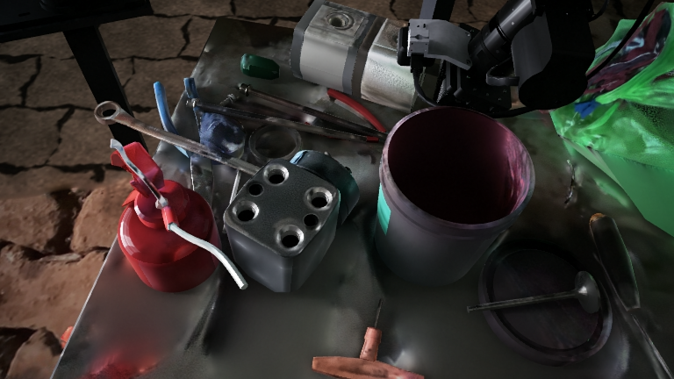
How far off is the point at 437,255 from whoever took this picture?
Roughly 0.449m.
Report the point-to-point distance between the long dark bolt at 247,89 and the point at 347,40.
Roughly 0.143m.
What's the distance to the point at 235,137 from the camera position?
Roughly 0.591m.
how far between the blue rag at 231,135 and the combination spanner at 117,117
Roughly 0.130m.
